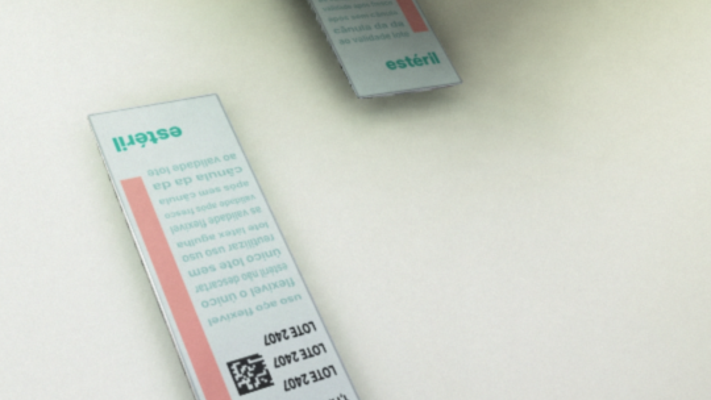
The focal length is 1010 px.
Tell me the distance from the viewpoint to the spot at pixel (66, 267). Answer in a sentence. In this image, the depth of the spot at pixel (66, 267) is roughly 24.8 cm.
Is the spot at pixel (111, 28) in front of the spot at pixel (132, 253), as seen from the camera? (yes/no) No
What's the 3D distance the spot at pixel (183, 107) to the flat rectangular medical packet at pixel (210, 195)? Answer in a sentence. Between the spot at pixel (183, 107) and the flat rectangular medical packet at pixel (210, 195), the distance is 2.9 cm.
How much distance separates the camera from the flat rectangular medical packet at pixel (210, 195)? Answer in a sentence. Measured from the camera, the flat rectangular medical packet at pixel (210, 195) is 26.1 cm away.
